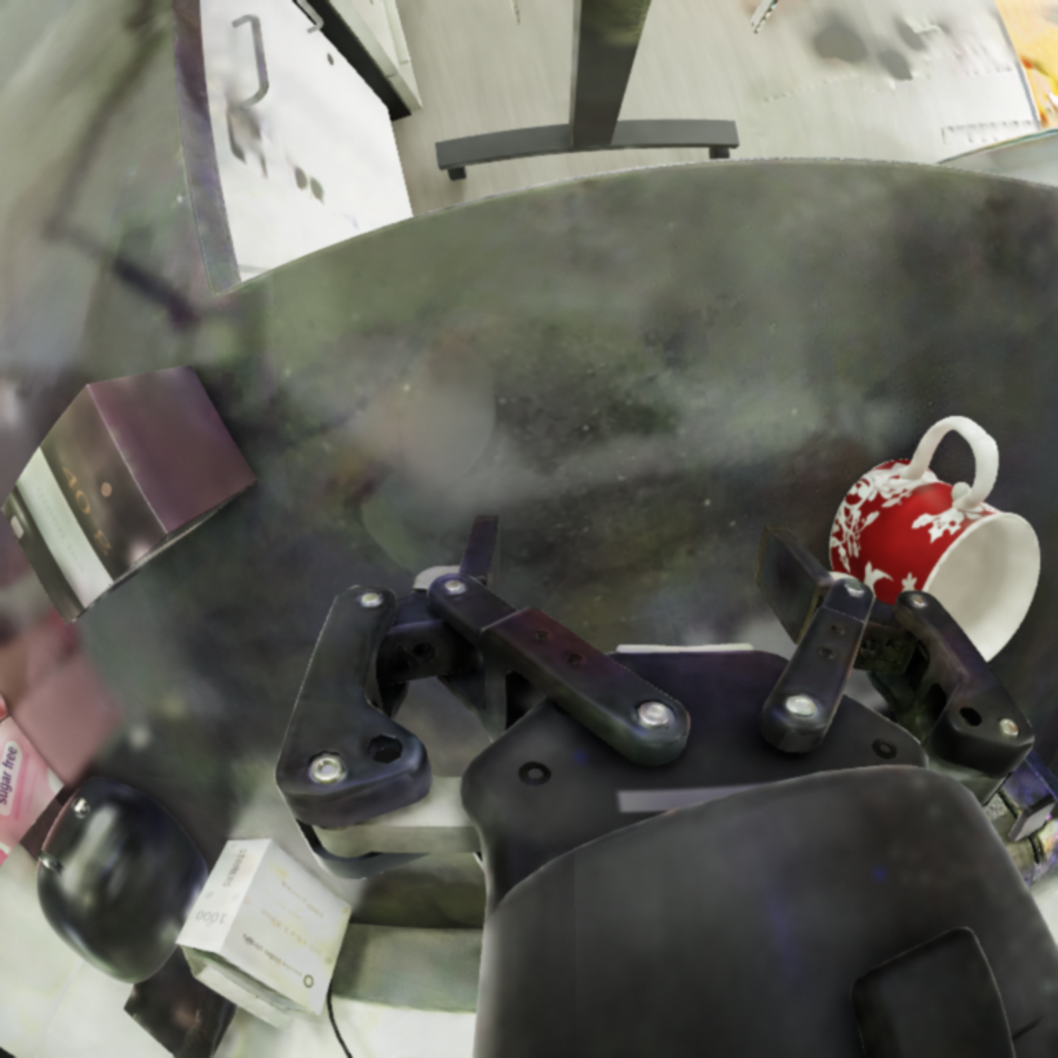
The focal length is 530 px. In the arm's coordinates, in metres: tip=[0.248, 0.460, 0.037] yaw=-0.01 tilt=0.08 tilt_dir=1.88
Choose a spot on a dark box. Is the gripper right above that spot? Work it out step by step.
Dark box: at (142, 429)
Where the gripper would land: (602, 456)
Error right in the picture ≈ -0.221 m
Error up in the picture ≈ 0.030 m
Picture right, in the arm's axes = (cos(yaw), sin(yaw)) = (cos(-0.01), sin(-0.01)) = (1.000, -0.010)
Picture up, in the arm's axes = (-sin(yaw), cos(yaw)) = (0.010, 1.000)
Move = error right × picture right + error up × picture up = -0.221 × (1.000, -0.010) + 0.030 × (0.010, 1.000) = (-0.221, 0.032) m
Goal = tip + move = (0.248, 0.460) + (-0.221, 0.032) = (0.027, 0.492) m
Length of the move = √((-0.221)² + 0.032²) = 0.223 m
Lined up (within 0.02 m)? 0.223 ≥ 0.02, so no
